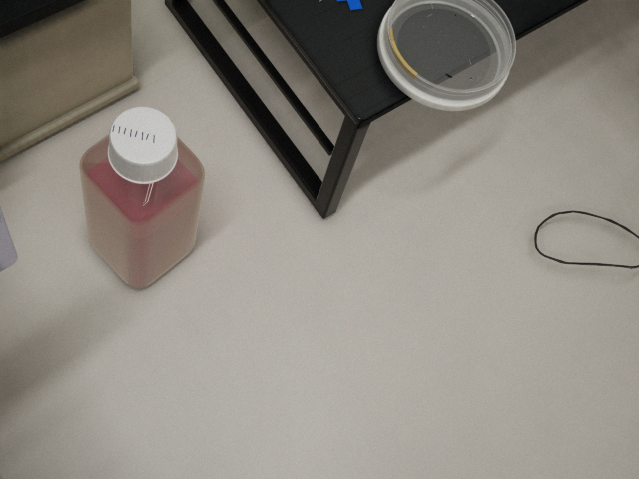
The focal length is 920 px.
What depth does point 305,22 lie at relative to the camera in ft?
2.047

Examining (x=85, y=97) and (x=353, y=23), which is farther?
(x=85, y=97)

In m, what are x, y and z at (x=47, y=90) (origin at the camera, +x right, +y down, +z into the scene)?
(-0.198, -0.109, 0.673)

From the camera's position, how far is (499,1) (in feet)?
2.167

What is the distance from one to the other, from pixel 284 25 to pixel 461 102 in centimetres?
12.9

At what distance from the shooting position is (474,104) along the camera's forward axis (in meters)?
0.615

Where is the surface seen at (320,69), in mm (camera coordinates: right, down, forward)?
(1, -113, 611)

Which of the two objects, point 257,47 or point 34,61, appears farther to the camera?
point 257,47

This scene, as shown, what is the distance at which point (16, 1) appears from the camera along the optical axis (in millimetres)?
574

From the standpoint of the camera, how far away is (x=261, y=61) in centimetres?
69.2

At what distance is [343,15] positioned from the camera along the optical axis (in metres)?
0.631

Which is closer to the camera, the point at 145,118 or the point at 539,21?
the point at 145,118

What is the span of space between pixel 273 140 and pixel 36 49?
0.655 feet

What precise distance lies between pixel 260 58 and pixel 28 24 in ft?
0.584

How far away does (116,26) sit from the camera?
0.663 m

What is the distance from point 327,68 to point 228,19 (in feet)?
0.424

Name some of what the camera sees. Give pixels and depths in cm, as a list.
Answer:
- white capped bottle (122,193): 56.8 cm
- black raised platform (339,58): 61.8 cm
- petri dish lid (435,44): 61.0 cm

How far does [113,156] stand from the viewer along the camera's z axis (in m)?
0.551
